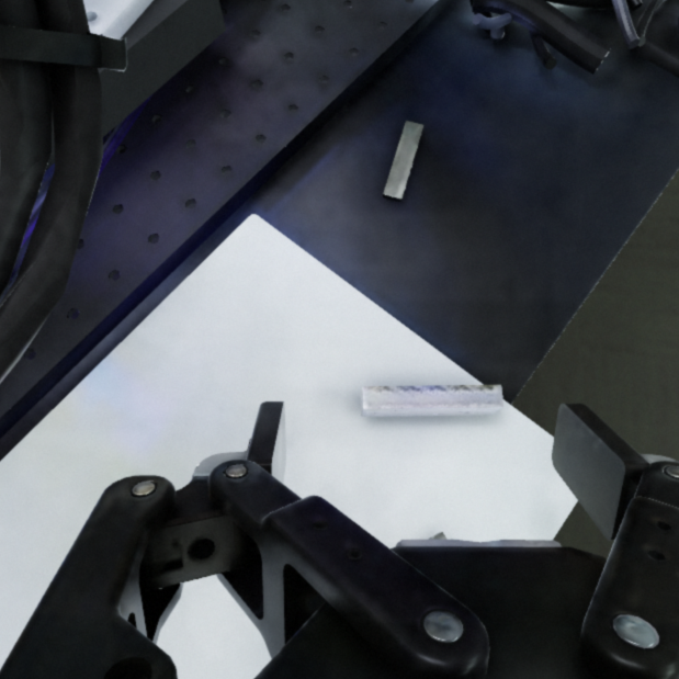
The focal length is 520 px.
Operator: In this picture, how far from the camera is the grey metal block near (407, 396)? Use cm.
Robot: 21.8 centimetres
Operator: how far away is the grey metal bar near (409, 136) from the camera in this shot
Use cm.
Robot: 28.1 centimetres
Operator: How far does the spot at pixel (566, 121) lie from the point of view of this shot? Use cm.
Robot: 29.0 centimetres
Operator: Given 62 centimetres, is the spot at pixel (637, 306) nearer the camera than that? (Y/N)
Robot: N
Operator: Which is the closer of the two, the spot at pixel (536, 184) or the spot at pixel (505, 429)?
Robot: The spot at pixel (505, 429)
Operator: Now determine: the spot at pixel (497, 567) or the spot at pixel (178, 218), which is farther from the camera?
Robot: The spot at pixel (178, 218)
